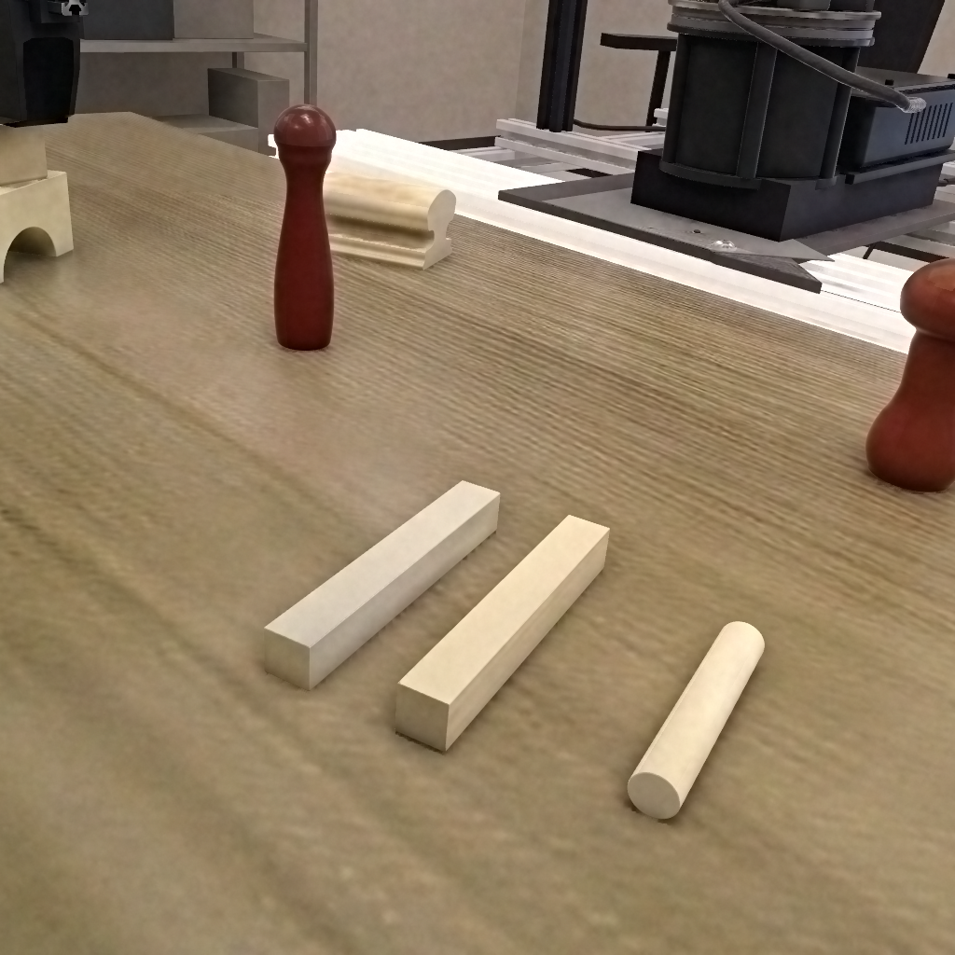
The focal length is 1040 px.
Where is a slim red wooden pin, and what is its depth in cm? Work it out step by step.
Location: (299, 286)
Edges: (304, 104), (304, 350)
Apparent span = 350 − 104 = 246 px
Real span ≈ 7.2 cm
Distance from the camera = focal length × real span / apparent span = 1040 × 7.2 / 246 = 30.4 cm
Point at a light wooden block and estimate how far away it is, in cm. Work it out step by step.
Location: (375, 232)
Edges: (380, 262), (393, 180)
Apparent span = √((393 − 380)² + (262 − 180)²) = 83 px
Real span ≈ 3.3 cm
Distance from the camera = focal length × real span / apparent span = 1040 × 3.3 / 83 = 41.3 cm
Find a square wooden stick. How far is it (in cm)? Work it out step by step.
Location: (326, 616)
Edges: (360, 556), (404, 608)
Apparent span = √((404 − 360)² + (608 − 556)²) = 68 px
Real span ≈ 1.3 cm
Distance from the camera = focal length × real span / apparent span = 1040 × 1.3 / 68 = 19.9 cm
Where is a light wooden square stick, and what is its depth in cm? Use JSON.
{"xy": [453, 663], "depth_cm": 17.2}
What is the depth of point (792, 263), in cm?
45.2
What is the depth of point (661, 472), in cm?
26.8
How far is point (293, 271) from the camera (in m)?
0.312
